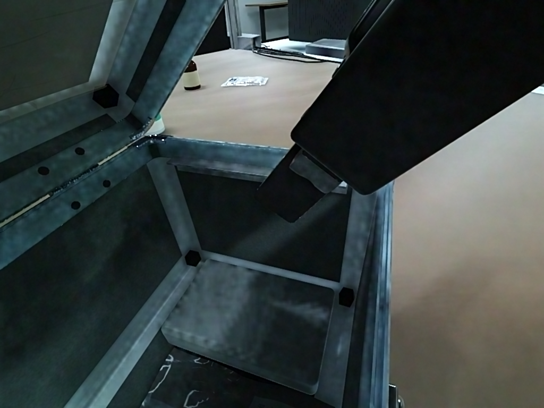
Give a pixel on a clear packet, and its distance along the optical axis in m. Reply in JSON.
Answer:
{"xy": [236, 82], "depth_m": 0.738}

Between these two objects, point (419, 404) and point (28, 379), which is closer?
point (28, 379)

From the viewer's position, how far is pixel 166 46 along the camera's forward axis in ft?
0.47

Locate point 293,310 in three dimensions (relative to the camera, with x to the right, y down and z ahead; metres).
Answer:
(0.014, 0.071, 0.185)

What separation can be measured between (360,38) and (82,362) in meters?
0.21

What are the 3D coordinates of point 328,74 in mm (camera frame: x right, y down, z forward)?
(156, -361, 770)

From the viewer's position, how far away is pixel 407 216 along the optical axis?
28.9cm

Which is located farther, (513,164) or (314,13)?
(314,13)

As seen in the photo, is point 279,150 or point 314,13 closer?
point 279,150

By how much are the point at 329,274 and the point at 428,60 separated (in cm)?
18.1

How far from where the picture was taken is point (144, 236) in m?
0.20

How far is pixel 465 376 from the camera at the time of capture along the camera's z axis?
17.1 cm

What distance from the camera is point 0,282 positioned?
11.9 cm

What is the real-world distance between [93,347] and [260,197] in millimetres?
148

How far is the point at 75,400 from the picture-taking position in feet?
0.54

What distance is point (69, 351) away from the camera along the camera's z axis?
155mm

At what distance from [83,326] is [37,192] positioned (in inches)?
3.29

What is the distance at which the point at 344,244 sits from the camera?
0.18 m
